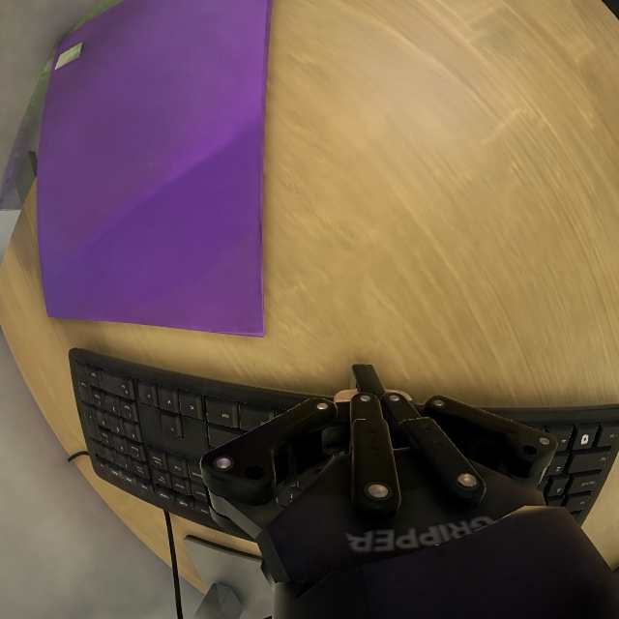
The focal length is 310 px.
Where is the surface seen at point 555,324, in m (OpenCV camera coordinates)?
(0.143, 0.009, 0.140)

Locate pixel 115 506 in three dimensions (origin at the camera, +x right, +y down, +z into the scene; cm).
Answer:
(-25.3, 25.7, 29.1)

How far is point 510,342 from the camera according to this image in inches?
5.89

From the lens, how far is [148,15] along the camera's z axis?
14.1 cm

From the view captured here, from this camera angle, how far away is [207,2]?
133 millimetres

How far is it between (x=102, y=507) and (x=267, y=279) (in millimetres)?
404

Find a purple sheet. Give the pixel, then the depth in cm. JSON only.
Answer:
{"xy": [176, 122], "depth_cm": 15.9}

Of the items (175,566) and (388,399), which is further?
(175,566)

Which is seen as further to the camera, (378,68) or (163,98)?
(163,98)

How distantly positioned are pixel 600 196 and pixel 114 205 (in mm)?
318

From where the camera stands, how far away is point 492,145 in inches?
5.10

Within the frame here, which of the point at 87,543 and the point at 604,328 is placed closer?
the point at 604,328

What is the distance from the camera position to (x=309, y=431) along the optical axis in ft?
0.346

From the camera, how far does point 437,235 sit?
148 mm

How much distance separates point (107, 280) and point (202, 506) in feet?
0.620

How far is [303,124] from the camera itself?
15.1cm

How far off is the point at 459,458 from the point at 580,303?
0.137m

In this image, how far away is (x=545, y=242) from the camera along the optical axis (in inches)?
5.24
